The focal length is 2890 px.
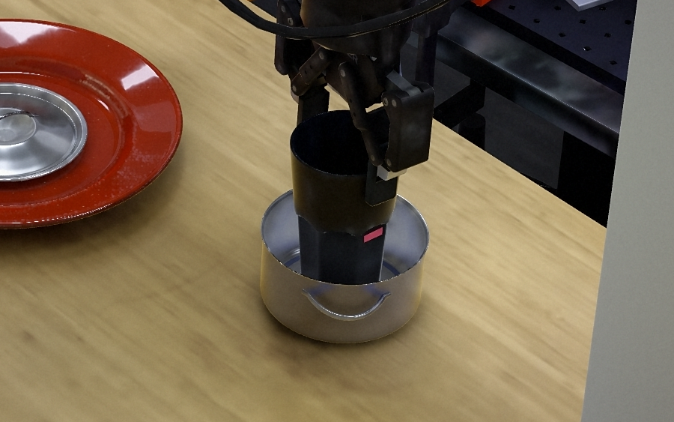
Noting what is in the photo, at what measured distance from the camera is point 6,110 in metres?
2.15

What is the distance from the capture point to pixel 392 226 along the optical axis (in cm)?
204.2

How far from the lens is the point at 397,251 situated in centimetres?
205.0

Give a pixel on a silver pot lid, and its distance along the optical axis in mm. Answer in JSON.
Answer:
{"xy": [40, 146], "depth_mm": 2116}

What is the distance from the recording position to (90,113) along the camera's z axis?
2.17m

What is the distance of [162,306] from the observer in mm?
2003

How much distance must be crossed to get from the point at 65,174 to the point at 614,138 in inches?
16.30

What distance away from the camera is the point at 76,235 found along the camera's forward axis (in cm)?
205.9

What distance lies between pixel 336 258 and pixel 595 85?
1.133 ft

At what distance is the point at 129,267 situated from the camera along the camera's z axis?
80.11 inches

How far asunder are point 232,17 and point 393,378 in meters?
0.44

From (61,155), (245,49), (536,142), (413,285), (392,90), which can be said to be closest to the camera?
(392,90)

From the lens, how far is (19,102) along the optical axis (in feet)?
7.08

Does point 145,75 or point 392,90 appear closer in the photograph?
point 392,90

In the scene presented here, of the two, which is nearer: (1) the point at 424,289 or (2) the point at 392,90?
(2) the point at 392,90

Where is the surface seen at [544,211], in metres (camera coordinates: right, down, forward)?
(0.152, 0.000, 2.115)

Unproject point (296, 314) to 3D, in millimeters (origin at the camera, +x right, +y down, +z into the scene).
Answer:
(-27, 71, 1974)

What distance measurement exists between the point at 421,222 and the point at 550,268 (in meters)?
0.12
